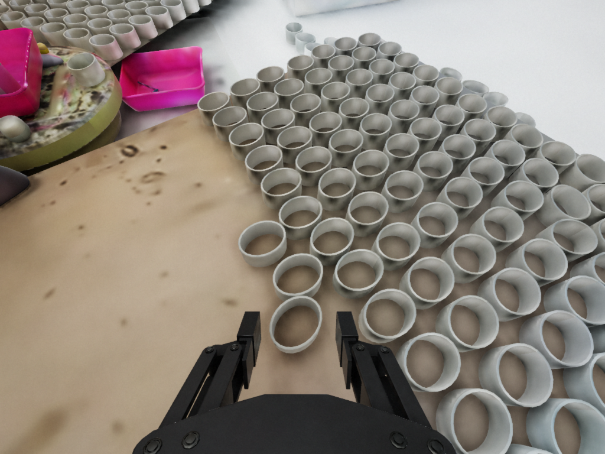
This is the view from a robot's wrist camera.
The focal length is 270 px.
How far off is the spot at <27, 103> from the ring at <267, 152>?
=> 23.2 centimetres
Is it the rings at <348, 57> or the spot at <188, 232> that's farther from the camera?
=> the rings at <348, 57>
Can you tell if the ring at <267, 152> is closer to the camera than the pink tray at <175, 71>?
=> yes
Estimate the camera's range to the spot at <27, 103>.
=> 25.4 centimetres
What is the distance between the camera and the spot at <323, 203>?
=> 22.0 centimetres
